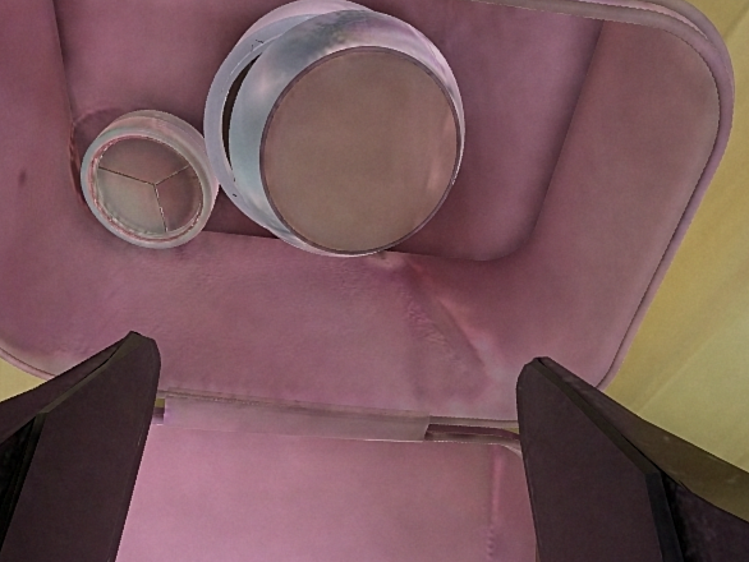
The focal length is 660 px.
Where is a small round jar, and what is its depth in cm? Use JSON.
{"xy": [161, 164], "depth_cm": 23.4}
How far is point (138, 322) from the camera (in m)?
0.223
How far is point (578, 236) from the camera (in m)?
0.216
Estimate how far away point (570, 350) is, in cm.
20.7
